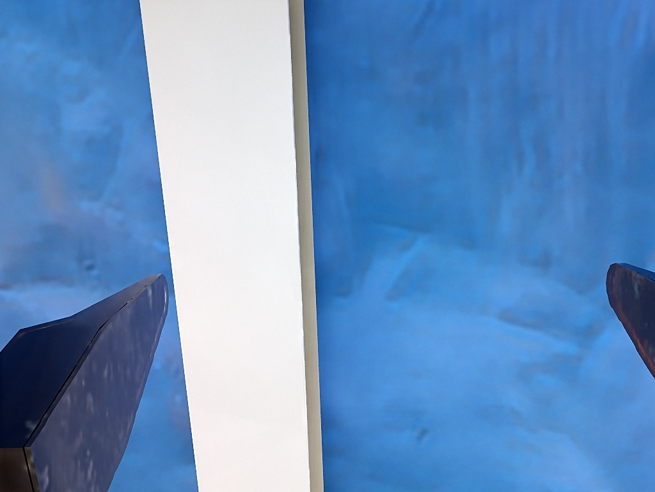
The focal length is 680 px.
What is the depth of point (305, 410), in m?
0.268
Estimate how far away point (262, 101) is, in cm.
22.3
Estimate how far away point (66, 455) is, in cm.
7.9
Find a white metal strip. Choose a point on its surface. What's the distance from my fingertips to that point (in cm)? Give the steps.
Where the fingertips would meet: at (384, 269), depth ≈ 13.4 cm
White metal strip: at (258, 372), depth ≈ 26.1 cm
Ahead = object depth − fingertip depth = 26.1 − 13.4 = 12.7 cm
Right of the fingertips ≈ -3.8 cm
Down from the fingertips ≈ 4.4 cm
Straight-line distance = √(ahead² + right² + down²) = √(12.7² + (-3.8)² + 4.4²) = 14.0 cm
